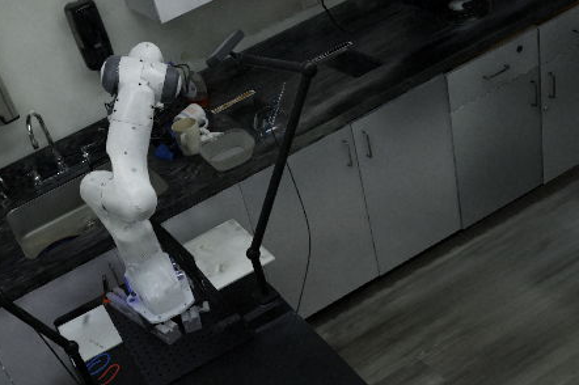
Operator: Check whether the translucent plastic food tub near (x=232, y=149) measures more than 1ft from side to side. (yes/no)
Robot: No.
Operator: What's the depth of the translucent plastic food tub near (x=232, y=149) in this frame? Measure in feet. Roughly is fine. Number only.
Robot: 8
